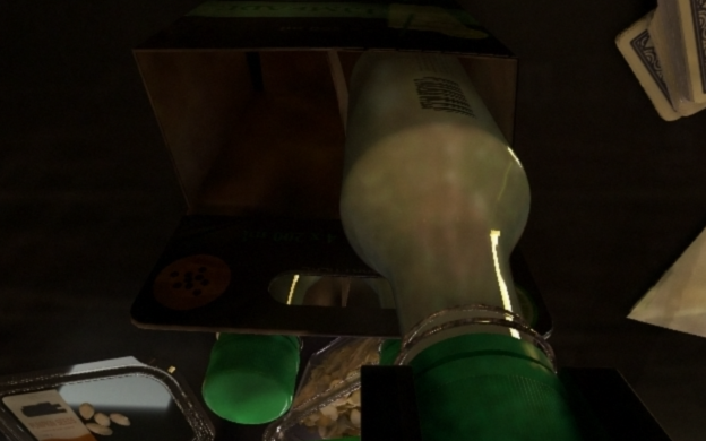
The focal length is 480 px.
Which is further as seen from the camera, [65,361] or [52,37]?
[65,361]

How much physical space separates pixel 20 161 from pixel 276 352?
24.1 cm

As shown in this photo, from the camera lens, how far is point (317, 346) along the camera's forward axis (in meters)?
0.379

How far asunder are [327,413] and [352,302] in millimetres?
177

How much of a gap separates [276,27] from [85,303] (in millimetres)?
289

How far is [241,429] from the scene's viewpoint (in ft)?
1.457

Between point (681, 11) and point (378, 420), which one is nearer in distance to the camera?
point (378, 420)

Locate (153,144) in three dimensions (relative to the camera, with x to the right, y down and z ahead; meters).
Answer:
(-0.117, -0.046, 0.278)

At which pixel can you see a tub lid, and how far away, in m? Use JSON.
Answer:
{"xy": [164, 394], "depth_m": 0.409}

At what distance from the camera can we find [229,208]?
16.3 centimetres

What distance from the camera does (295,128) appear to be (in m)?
0.218

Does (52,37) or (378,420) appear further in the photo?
(52,37)

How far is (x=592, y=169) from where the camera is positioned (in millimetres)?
283

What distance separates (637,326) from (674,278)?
52mm

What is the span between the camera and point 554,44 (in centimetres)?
23.9

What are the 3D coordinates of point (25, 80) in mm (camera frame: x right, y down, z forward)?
(-178, -77, 256)

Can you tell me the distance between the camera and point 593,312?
0.354m

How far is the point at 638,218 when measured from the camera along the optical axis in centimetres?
30.4
